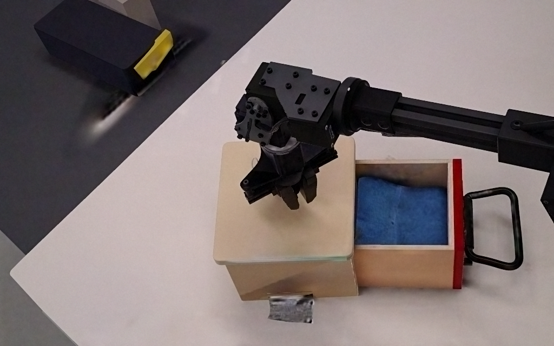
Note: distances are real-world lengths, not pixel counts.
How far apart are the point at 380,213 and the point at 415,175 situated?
58 millimetres

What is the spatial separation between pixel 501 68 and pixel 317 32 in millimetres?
262

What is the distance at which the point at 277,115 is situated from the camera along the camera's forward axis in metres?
0.62

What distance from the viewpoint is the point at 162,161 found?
100.0 centimetres

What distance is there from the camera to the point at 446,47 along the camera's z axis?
1.03 m

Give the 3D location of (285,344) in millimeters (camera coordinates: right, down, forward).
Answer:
(10, 187, 827)

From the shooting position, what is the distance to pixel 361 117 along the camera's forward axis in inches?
22.93

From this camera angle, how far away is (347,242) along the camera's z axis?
0.77m

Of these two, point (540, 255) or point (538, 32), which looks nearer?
point (540, 255)

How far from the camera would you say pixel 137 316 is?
87.6 centimetres

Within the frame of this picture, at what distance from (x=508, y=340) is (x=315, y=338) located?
20.3cm

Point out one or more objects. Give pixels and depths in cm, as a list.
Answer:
- drawer [386,263]: 79.7 cm

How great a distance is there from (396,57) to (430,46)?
5.0 cm

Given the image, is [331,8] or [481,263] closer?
[481,263]

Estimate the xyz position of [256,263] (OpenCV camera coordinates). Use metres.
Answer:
(-0.021, 0.093, 0.779)

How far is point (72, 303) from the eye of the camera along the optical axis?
2.955ft

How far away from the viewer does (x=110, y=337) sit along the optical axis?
867 millimetres
